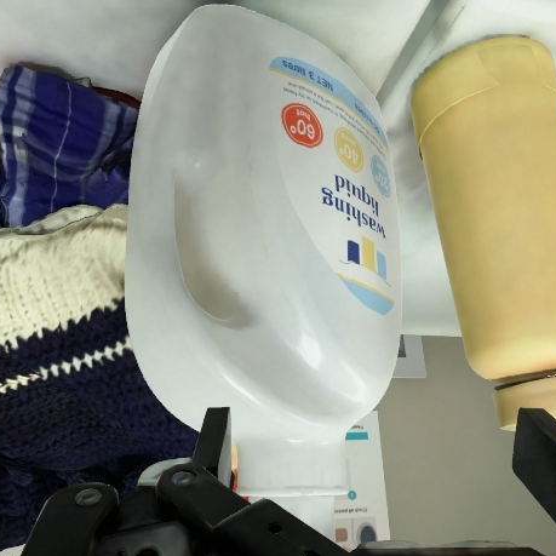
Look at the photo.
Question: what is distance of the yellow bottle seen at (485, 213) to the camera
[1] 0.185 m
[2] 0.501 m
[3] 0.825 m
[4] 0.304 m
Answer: 4

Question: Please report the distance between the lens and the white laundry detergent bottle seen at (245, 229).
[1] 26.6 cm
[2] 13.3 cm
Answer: 1

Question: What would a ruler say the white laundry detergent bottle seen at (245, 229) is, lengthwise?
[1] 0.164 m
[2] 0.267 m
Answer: 2

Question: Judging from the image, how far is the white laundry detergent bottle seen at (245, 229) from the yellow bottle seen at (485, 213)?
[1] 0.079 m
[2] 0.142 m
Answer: 2

